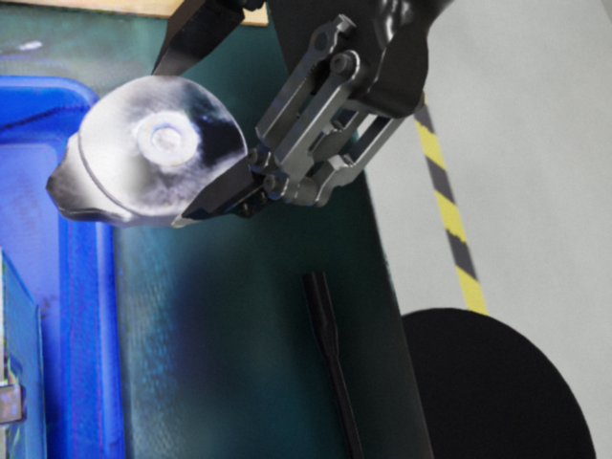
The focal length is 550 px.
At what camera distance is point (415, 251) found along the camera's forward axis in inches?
49.63

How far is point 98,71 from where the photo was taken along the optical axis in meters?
0.36

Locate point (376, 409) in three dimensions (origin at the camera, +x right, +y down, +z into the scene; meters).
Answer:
(0.041, 0.106, 0.320)

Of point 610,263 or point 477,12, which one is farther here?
point 477,12

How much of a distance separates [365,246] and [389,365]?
0.08 m

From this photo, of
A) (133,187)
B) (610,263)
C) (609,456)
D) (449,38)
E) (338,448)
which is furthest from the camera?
(449,38)

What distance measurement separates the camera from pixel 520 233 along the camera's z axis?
136.6 centimetres

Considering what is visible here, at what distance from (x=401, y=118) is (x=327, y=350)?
6.58 inches

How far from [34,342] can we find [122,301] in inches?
2.09

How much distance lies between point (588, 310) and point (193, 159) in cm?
133.7

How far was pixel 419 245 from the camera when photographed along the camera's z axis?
1.27 meters

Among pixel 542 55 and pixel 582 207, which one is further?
pixel 542 55

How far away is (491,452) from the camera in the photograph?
0.65m

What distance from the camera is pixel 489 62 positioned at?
1.58 metres

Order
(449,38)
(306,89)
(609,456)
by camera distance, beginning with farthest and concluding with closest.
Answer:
(449,38) > (609,456) > (306,89)

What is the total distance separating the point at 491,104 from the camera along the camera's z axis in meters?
1.52

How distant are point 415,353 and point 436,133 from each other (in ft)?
2.88

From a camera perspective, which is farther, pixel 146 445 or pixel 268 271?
pixel 268 271

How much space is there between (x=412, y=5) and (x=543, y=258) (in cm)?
132.8

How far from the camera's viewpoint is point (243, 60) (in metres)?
0.39

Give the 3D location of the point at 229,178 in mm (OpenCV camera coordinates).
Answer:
(-28, -19, 199)

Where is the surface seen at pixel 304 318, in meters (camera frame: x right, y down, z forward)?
(-0.001, 0.054, 0.330)

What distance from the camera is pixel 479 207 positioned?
1364 mm
